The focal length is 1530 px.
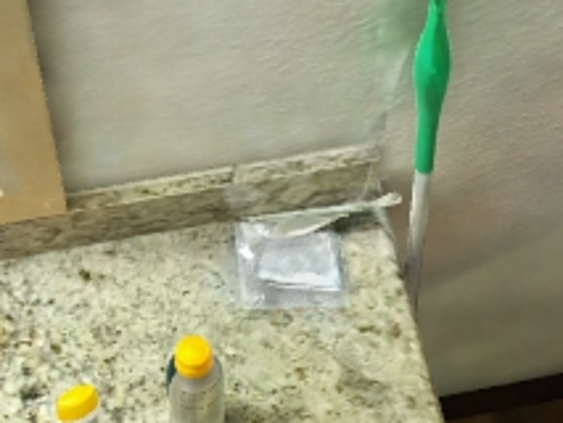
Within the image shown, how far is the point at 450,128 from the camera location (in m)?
1.547

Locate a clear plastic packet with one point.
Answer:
(323, 284)

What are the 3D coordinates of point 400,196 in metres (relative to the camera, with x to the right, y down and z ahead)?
(0.124, -0.015, 1.593)

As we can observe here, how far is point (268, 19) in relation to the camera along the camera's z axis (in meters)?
1.311

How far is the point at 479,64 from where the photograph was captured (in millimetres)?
1449

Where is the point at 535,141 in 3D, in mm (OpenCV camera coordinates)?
(267, -74, 1611)

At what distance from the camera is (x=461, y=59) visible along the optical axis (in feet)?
4.704

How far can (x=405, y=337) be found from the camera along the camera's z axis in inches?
59.98

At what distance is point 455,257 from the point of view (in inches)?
72.21

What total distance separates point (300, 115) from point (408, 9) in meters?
0.173

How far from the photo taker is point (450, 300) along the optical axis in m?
1.949

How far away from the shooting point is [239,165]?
1.517 meters

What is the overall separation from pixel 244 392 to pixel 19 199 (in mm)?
284
